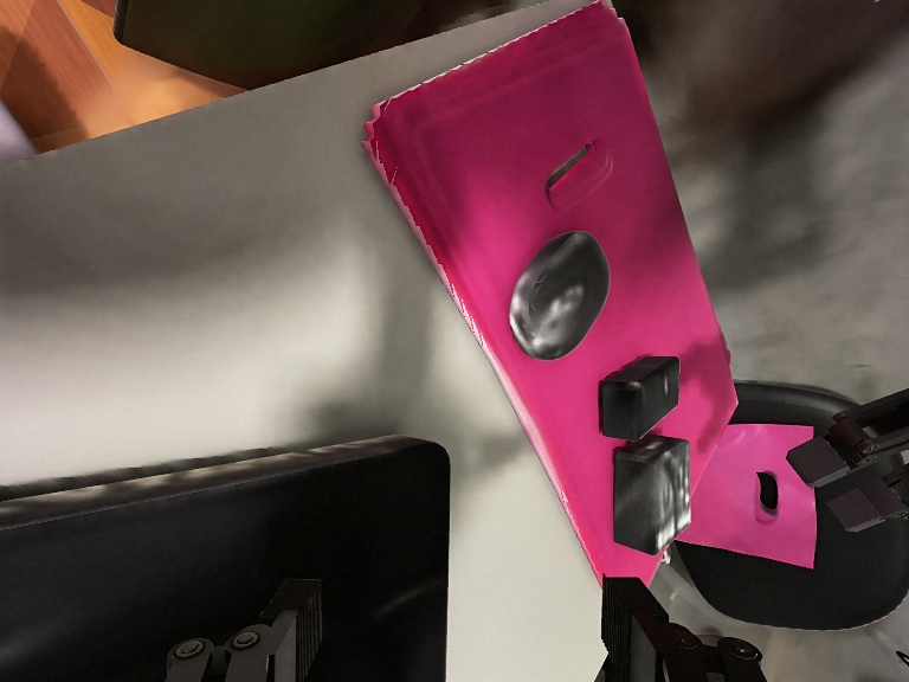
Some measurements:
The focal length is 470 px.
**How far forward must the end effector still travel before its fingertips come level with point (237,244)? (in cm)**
Roughly 6.8 centimeters.

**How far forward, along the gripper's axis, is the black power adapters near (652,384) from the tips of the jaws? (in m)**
Roughly 0.194 meters.

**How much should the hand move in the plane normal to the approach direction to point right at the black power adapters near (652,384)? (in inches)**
Right 5.2 inches, up 1.3 inches.

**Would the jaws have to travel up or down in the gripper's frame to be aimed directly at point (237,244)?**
Up.

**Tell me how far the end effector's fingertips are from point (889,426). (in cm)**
Roughly 21.4 centimeters.

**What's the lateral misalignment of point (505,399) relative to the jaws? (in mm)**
Right 29 millimeters.

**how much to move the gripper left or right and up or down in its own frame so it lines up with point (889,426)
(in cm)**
Right 19.3 centimeters, up 2.7 centimeters.

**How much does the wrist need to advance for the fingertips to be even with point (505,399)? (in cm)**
Roughly 16.2 centimeters.

